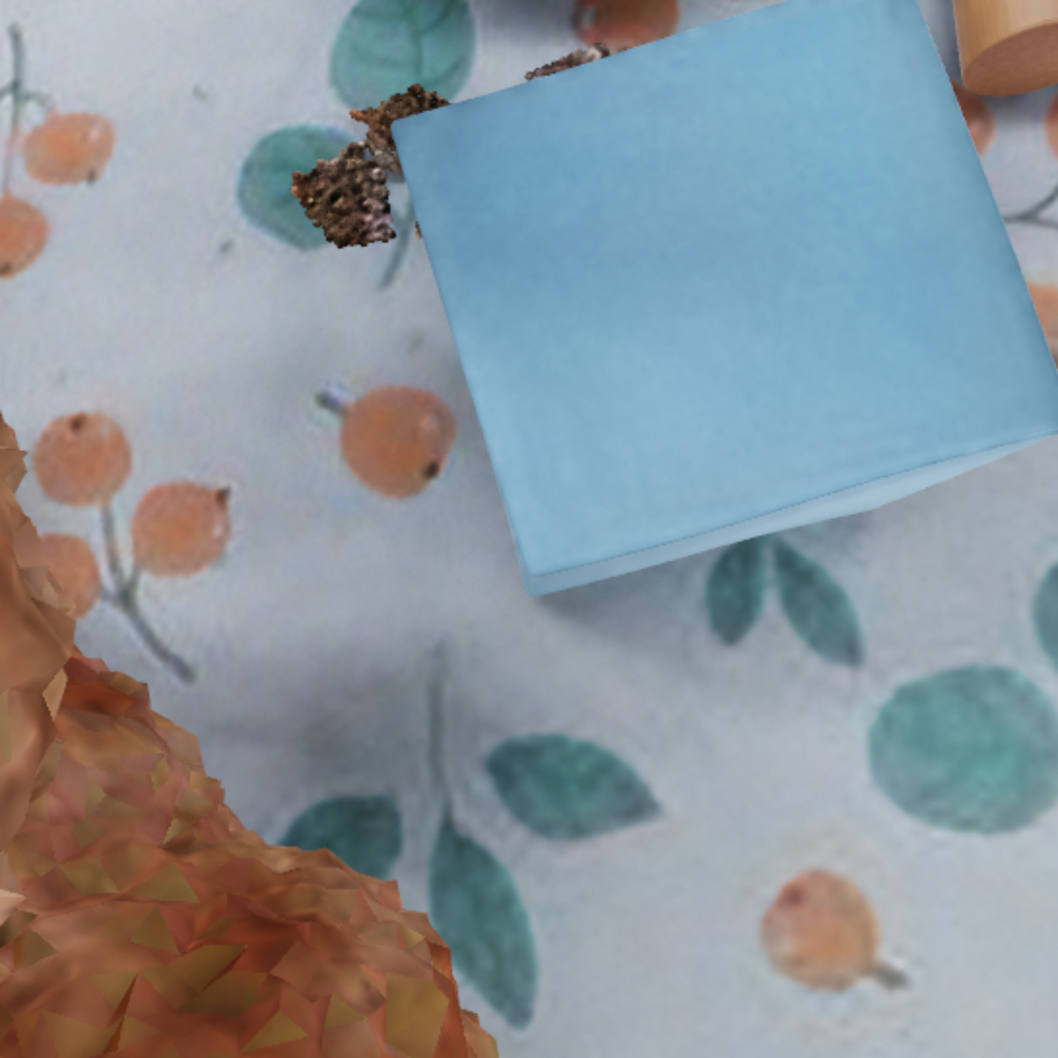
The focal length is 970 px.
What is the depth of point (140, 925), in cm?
9.8
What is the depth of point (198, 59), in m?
0.227
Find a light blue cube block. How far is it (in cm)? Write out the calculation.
Location: (641, 377)
Edge pixels: (461, 362), (997, 205)
Span in pixels = √((997 − 461)² + (362 − 205)²) = 559 px
Physical span ≈ 7.5 cm
Depth = focal length × physical span / span in pixels = 970 × 7.5 / 559 = 13.0 cm
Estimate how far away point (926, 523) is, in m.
0.193
